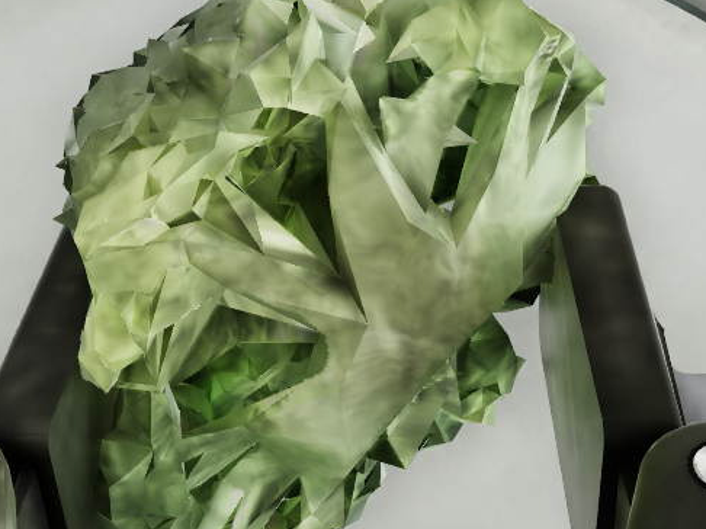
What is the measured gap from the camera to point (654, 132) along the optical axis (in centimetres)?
16.3

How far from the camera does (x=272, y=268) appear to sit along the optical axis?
0.355ft

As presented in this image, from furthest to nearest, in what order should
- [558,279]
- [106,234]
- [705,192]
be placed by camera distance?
[705,192]
[558,279]
[106,234]

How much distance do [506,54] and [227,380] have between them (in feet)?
0.138

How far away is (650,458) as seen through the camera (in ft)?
0.302

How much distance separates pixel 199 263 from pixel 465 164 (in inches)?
1.07

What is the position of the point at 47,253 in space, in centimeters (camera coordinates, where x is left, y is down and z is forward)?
(3.9, -0.1, 16.8)

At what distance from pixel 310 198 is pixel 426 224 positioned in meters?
0.012

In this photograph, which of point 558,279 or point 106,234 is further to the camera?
point 558,279

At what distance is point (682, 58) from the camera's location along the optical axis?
161 mm

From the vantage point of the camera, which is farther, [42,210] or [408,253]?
[42,210]

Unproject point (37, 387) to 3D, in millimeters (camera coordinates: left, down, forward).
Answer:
(25, 10, 105)

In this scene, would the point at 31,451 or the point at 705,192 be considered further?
the point at 705,192

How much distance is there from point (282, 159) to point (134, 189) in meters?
0.019

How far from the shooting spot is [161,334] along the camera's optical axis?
10.5 centimetres

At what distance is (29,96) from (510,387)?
7.0 centimetres

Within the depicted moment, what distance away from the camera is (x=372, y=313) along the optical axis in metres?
0.111

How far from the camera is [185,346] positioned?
0.350 feet

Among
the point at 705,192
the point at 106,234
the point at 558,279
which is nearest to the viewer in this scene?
the point at 106,234

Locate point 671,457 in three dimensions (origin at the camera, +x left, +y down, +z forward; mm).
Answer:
(-23, 14, 91)

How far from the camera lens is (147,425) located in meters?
0.111

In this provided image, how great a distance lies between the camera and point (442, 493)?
0.585ft

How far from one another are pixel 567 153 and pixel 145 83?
0.040 metres
